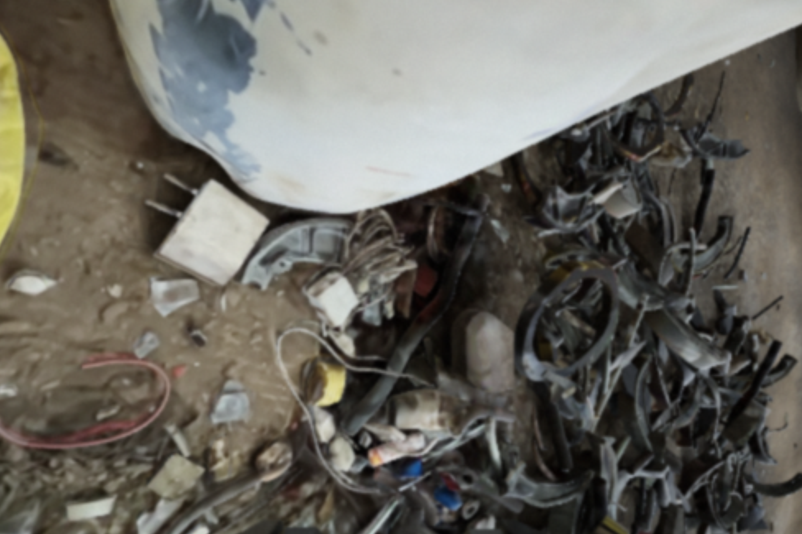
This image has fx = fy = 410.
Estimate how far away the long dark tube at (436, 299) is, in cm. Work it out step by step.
True span ≈ 17.5 cm
Opposite edges: (397, 372), (481, 217)
Span in the image = √((481 - 397)² + (372 - 217)²) = 176 px
Depth = focal length · true span / span in the image = 410 · 17.5 / 176 = 40.8 cm
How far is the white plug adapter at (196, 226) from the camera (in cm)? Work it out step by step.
True span ≈ 6.6 cm
Opposite edges: (161, 203), (246, 258)
Span in the image = √((246 - 161)² + (258 - 203)²) = 101 px
Depth = focal length · true span / span in the image = 410 · 6.6 / 101 = 26.8 cm
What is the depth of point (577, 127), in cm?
47.7
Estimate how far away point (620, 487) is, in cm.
53.7
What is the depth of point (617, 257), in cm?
51.7
